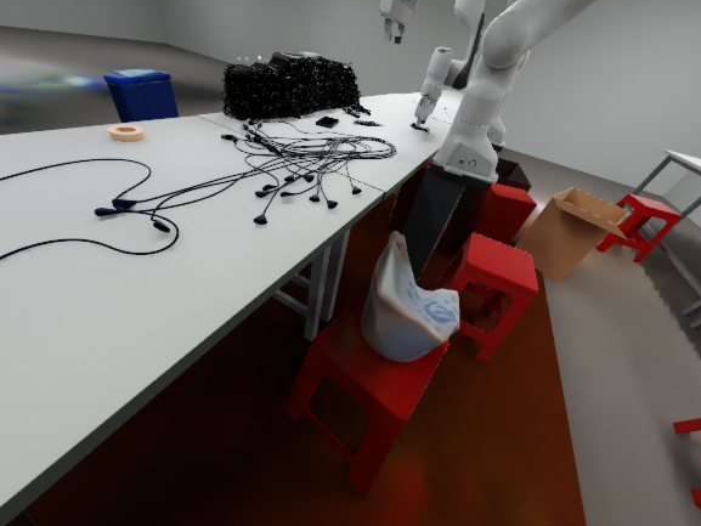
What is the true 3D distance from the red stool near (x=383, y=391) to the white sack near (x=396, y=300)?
approximately 20.2 centimeters
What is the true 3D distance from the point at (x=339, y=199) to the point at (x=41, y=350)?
approximately 49.1 centimeters
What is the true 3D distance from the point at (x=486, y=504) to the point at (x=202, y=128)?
approximately 147.0 centimeters
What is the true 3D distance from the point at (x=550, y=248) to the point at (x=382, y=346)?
approximately 177.9 centimeters
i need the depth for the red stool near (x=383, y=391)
approximately 55.6 centimeters
